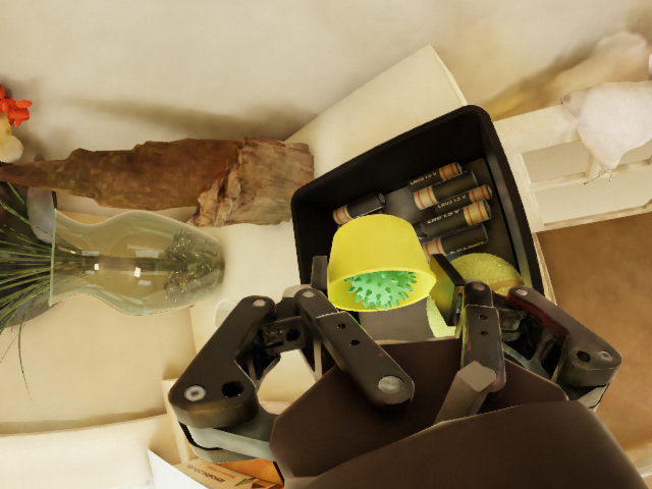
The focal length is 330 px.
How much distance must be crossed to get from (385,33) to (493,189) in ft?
0.522

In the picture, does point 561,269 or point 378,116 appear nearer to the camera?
point 378,116

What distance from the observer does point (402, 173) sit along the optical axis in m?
0.245

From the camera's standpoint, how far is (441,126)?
0.636 feet

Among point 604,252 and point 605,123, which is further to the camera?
point 604,252

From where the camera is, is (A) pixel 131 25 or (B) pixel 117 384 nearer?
(A) pixel 131 25

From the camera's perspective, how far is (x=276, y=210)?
0.320m

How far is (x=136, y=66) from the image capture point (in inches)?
8.13

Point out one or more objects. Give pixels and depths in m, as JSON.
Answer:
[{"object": "white cloth", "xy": [619, 116], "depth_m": 0.216}, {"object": "brown wood stump", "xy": [213, 176], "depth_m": 0.296}, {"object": "battery", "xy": [431, 198], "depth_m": 0.230}]

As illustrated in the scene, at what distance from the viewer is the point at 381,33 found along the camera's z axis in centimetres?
23.6

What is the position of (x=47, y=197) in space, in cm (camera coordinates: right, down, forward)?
(-26.0, -4.4, 22.6)

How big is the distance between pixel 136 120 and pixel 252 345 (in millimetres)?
264

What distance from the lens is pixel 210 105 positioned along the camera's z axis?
27.9cm

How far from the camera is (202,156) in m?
0.277

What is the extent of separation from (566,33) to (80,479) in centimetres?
75.3

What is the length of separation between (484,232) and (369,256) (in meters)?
0.106

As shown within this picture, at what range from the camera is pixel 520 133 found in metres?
0.294

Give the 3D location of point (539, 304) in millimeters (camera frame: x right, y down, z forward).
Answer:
(83, 23, 107)
